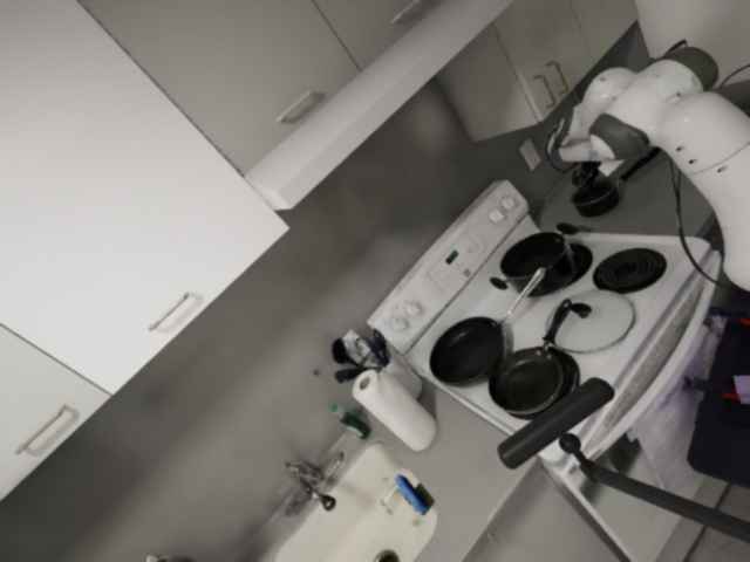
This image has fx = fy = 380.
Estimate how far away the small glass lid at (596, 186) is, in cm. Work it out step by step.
True span ≈ 15.1 cm
Edges: (577, 204), (608, 176)
Apparent span = √((608 − 577)² + (204 − 176)²) = 42 px
Depth = focal length × true span / apparent span = 380 × 15.1 / 42 = 136.6 cm
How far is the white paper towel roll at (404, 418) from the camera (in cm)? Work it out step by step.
True span ≈ 29.3 cm
Edges: (361, 374), (429, 443)
Apparent span = √((429 − 361)² + (443 − 374)²) = 97 px
Depth = focal length × true span / apparent span = 380 × 29.3 / 97 = 114.8 cm
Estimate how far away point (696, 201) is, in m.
1.140
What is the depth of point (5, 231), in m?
0.665
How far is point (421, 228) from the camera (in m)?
1.386
